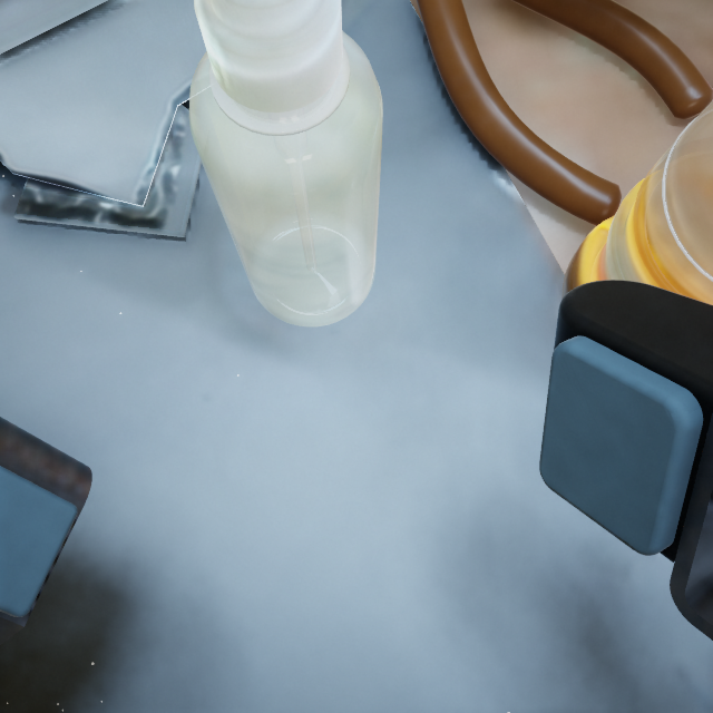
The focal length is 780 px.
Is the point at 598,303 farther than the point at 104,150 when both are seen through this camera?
No

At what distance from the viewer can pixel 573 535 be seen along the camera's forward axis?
189mm

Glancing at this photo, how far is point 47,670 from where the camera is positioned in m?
0.182

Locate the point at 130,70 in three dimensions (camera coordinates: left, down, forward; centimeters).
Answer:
(6.2, -7.8, 21.4)

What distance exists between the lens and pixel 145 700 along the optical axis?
18.0cm

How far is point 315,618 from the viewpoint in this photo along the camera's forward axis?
18.5 centimetres

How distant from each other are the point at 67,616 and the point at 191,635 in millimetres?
30

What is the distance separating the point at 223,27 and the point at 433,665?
144 mm

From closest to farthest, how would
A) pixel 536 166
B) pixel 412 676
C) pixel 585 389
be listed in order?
1. pixel 585 389
2. pixel 412 676
3. pixel 536 166

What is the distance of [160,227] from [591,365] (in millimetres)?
148

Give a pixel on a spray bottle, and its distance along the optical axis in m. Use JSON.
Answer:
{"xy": [310, 210], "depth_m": 0.135}

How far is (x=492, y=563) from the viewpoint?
0.616 ft

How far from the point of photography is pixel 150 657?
18.2cm

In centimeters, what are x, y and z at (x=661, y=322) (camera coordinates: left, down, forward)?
(-3.5, -0.4, 8.9)

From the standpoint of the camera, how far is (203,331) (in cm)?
20.4

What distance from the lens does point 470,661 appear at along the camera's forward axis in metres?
0.182

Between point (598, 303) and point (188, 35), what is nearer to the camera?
point (598, 303)

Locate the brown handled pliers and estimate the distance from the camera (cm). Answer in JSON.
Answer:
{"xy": [450, 36], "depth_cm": 21.4}

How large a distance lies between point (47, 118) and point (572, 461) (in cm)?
17.5
